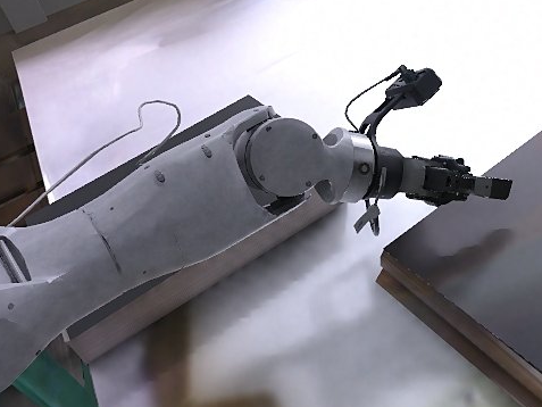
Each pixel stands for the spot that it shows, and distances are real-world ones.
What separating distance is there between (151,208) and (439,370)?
1.029ft

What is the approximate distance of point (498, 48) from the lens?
0.88m

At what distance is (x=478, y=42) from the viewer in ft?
2.99

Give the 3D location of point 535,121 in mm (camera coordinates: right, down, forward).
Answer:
(369, -116, 735)

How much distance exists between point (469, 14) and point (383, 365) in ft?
2.43

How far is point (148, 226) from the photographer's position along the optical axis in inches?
17.02

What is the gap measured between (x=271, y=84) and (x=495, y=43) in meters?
0.40

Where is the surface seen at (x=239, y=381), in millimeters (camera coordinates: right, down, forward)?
(-33, 183, 558)

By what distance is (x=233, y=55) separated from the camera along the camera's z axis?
1091 millimetres

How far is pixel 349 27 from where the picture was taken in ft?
3.48

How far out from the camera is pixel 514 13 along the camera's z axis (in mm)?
954

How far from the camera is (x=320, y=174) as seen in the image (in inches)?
19.91

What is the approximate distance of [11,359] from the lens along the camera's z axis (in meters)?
0.38

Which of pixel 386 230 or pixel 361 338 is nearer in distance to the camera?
pixel 361 338

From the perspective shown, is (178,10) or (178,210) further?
(178,10)

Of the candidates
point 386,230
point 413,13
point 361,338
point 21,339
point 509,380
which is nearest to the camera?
point 21,339

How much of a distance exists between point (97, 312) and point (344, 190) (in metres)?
0.30
